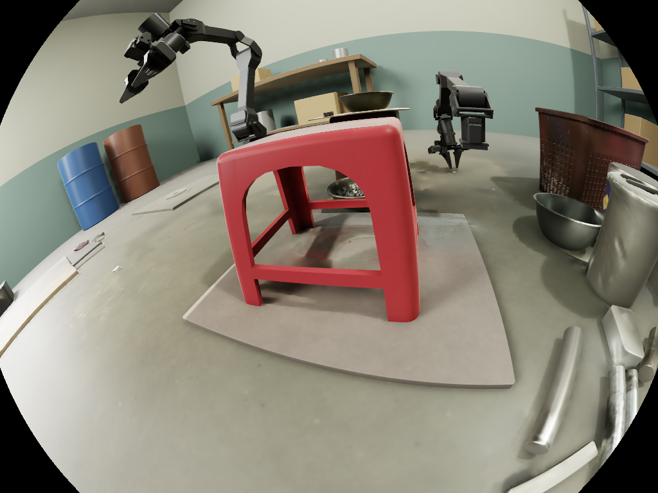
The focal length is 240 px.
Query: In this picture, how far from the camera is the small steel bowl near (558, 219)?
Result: 338 mm
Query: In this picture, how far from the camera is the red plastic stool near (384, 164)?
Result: 244 mm
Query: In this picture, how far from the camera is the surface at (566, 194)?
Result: 475 mm
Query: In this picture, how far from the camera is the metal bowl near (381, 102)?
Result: 722 mm
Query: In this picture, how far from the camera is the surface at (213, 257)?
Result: 603 mm
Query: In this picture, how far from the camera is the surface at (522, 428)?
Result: 152 mm
